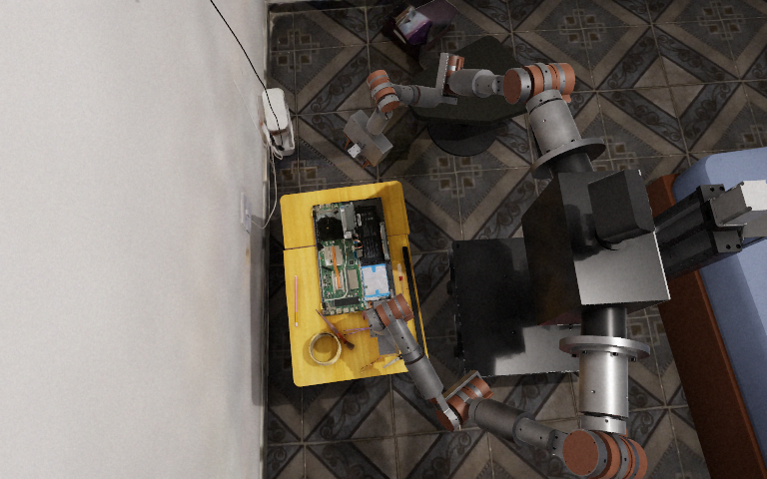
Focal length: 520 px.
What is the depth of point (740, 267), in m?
1.69
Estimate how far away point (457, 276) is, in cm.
179.2
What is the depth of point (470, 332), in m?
1.73
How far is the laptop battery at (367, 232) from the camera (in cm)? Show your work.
Physical size ≈ 17.4 cm
Endpoints: (365, 208), (371, 262)
Apparent size = sqrt((371 - 365)^2 + (262 - 208)^2) = 54 px
Distance = focal length * physical size / apparent size = 520 * 17.4 / 54 = 167.6 cm
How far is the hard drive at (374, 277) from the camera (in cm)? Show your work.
Physical size ≈ 9.8 cm
Endpoints: (373, 265), (377, 297)
Apparent size = sqrt((377 - 373)^2 + (297 - 265)^2) = 32 px
Distance = focal length * physical size / apparent size = 520 * 9.8 / 32 = 159.2 cm
